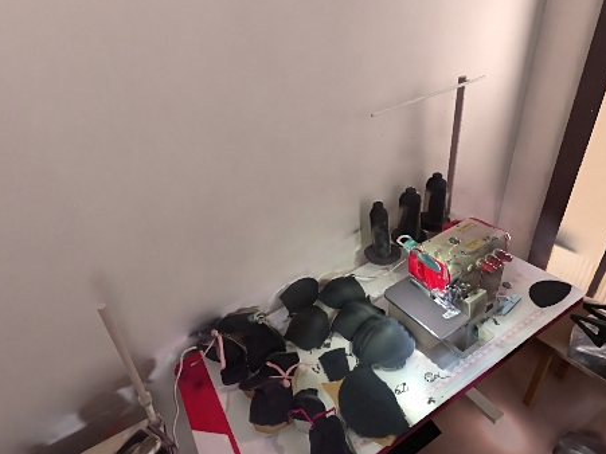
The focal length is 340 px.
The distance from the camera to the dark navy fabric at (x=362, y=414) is 0.85m.
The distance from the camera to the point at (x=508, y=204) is 1.71m.
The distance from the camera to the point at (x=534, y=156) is 1.52m.
